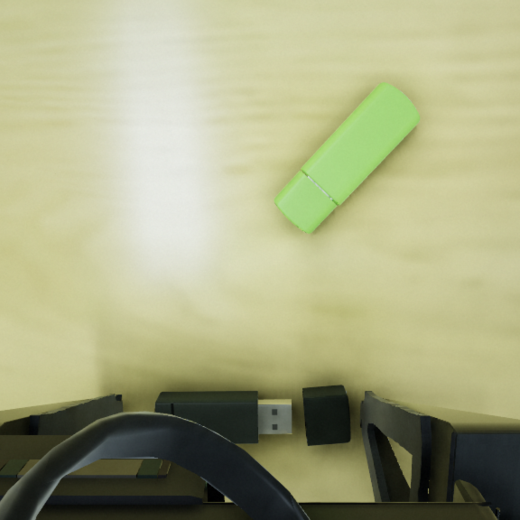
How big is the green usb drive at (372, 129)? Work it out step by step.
True size ≈ 4.1 cm
Edges: (319, 187), (405, 95)
Apparent size = √((405 − 319)² + (187 − 95)²) = 126 px
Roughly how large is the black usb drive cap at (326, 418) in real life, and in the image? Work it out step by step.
True size ≈ 2.1 cm
Edges: (324, 386), (329, 443)
Apparent size = √((329 − 324)² + (443 − 386)²) = 57 px
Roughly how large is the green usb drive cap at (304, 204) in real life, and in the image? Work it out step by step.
True size ≈ 1.7 cm
Edges: (285, 186), (322, 221)
Apparent size = √((322 − 285)² + (221 − 186)²) = 51 px
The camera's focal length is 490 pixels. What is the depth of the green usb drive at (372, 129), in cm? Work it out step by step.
Depth = focal length × true size / apparent size = 490 × 4.1 / 126 = 15.9 cm
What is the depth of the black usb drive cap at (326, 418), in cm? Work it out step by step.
Depth = focal length × true size / apparent size = 490 × 2.1 / 57 = 18.1 cm
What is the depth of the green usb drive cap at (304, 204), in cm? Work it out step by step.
Depth = focal length × true size / apparent size = 490 × 1.7 / 51 = 16.3 cm
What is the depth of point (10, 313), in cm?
18.2
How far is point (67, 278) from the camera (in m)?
0.18
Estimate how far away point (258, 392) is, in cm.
18.7
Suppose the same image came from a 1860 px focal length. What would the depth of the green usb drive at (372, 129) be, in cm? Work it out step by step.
Depth = focal length × true size / apparent size = 1860 × 4.1 / 126 = 60.5 cm
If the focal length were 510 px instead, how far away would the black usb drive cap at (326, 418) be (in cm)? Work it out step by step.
Depth = focal length × true size / apparent size = 510 × 2.1 / 57 = 18.8 cm
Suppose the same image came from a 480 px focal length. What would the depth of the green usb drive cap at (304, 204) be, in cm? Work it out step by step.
Depth = focal length × true size / apparent size = 480 × 1.7 / 51 = 16.0 cm
